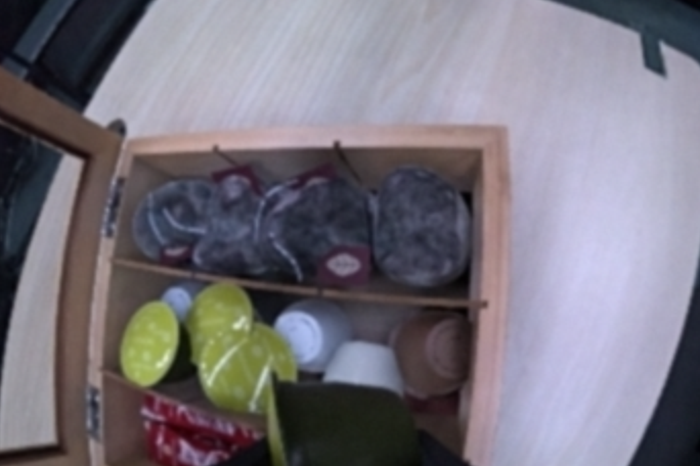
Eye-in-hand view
Prompt: offset fingertips→the brown capsule at pixel (x=422, y=354), gripper frame, all three axes
Give it in cm.
Response: right by 3.1, up by 0.1, forward by 6.3

Prompt: If the end effector should aim straight at the grey mesh tea bag at pixel (x=426, y=234), what in-plane move is needed? Give it in cm.
Response: right by 3.4, up by 5.5

Prompt: What's the remaining forward stroke to the grey mesh tea bag at pixel (x=426, y=234)? Give it in cm.
Response: 8.1

